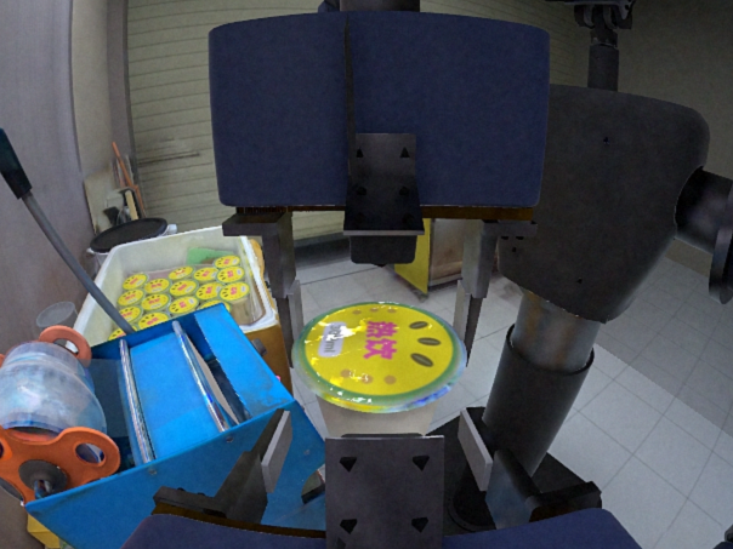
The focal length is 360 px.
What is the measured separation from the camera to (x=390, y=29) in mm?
117

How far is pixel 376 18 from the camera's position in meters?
0.12

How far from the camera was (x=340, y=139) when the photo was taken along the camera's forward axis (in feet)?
0.45

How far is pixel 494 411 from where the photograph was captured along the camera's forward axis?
58.3cm

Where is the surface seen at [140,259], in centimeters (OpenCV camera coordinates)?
(-70.6, -3.7, 96.0)

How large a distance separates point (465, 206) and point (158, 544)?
0.553ft

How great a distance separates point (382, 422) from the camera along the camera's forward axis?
163 millimetres

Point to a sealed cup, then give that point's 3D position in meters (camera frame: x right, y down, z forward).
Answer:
(380, 392), at (0.006, 0.054, 0.157)

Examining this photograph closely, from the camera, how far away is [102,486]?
19.6 centimetres

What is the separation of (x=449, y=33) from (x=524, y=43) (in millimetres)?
33

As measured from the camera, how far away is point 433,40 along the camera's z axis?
0.12m

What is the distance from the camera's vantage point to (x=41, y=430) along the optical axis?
0.596 ft

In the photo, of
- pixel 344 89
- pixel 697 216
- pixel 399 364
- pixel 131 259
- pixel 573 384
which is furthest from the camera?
pixel 131 259

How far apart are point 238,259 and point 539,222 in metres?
0.88

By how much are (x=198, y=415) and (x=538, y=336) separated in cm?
44.6

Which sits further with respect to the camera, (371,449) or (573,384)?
(573,384)

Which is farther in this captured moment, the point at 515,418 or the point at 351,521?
the point at 515,418

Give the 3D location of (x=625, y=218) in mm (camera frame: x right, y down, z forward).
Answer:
(268, -54, 298)
